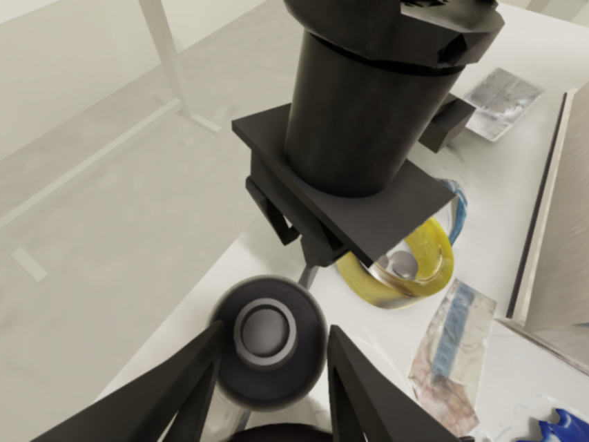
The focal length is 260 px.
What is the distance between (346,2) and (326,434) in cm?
14.9

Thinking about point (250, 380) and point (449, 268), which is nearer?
point (250, 380)

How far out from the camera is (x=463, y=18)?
0.246 ft

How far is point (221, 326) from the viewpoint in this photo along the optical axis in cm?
10.2

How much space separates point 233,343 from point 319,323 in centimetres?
4.1

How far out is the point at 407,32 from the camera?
2.59 inches

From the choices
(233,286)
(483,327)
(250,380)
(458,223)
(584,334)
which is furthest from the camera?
(458,223)

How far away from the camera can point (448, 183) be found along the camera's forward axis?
31.5 centimetres

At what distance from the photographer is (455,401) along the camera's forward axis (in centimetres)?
21.2

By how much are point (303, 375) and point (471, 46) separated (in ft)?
0.420

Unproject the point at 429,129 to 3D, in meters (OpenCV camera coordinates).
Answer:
(0.086, -0.058, 0.170)

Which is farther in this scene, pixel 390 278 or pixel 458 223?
pixel 458 223

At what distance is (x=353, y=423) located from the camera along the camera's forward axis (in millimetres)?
84

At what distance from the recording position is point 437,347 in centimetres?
23.4

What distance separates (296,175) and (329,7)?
0.066m

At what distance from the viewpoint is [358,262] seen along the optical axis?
217mm

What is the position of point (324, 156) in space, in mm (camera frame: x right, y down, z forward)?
(12, -26, 104)
